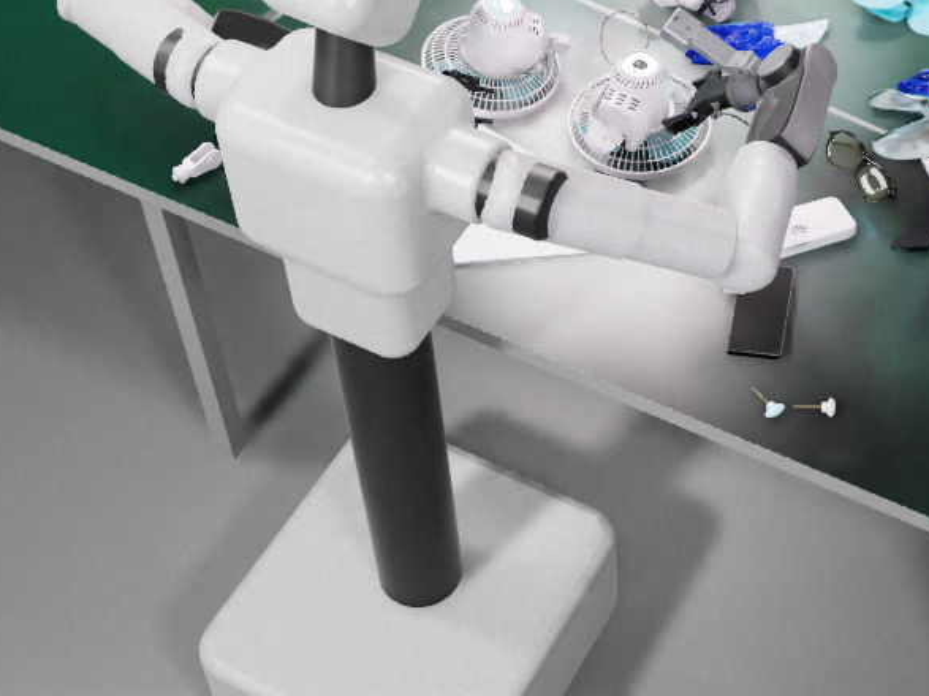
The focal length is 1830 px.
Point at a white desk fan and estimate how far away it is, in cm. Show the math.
Position in the image: (633, 102)
Edges: (572, 147), (671, 74)
Span in the image = √((671 - 572)² + (147 - 74)²) = 123 px
Actual span ≈ 18.1 cm
Distance = focal length × actual span / span in the image = 1830 × 18.1 / 123 = 269.3 cm
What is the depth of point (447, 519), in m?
2.64
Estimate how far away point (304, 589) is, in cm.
278.6
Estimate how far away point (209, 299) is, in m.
3.50
